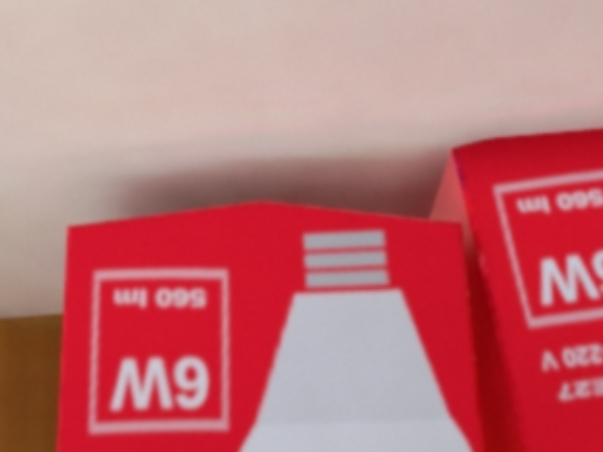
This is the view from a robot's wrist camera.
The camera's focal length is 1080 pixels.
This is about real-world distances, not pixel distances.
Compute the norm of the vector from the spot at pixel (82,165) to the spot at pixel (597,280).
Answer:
75 millimetres
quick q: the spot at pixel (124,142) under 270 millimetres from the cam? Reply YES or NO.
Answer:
YES
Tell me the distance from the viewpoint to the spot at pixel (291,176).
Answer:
166 millimetres
